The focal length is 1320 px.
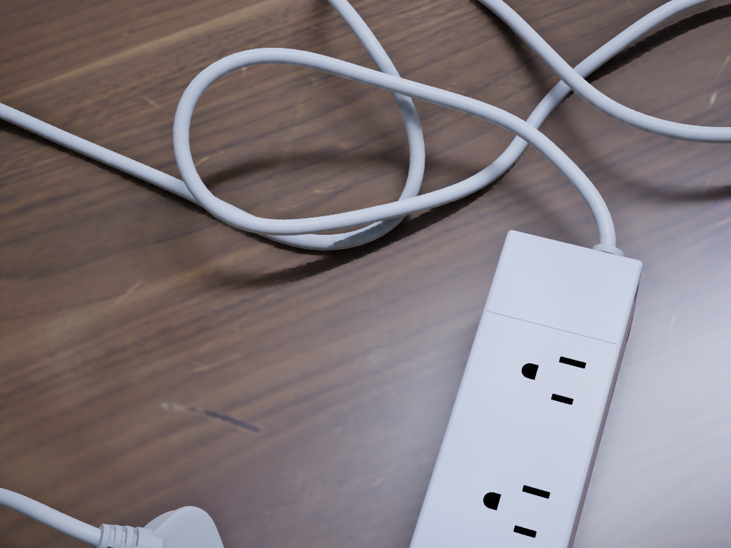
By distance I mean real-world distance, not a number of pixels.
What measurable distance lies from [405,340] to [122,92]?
6.35 inches

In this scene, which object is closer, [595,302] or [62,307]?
[595,302]

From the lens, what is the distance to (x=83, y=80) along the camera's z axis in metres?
0.545

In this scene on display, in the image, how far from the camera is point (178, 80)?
1.769ft

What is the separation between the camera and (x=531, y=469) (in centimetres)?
40.4

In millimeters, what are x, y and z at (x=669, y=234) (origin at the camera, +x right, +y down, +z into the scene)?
(112, -15, 487)

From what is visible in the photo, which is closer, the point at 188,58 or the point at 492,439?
the point at 492,439

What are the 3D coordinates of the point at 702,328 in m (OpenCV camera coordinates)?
(0.120, 0.019, 0.470)

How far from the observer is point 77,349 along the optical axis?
495 millimetres

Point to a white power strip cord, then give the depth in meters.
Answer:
(297,236), 0.497 meters

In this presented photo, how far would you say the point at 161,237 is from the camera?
20.09 inches

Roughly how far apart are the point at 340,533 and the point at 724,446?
0.135 meters

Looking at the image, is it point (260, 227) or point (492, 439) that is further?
point (260, 227)

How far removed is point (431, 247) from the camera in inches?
19.50

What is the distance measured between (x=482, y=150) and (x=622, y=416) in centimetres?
11.8

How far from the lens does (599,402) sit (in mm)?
411

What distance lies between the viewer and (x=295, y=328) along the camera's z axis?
48.8 cm

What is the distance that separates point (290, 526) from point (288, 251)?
106 mm
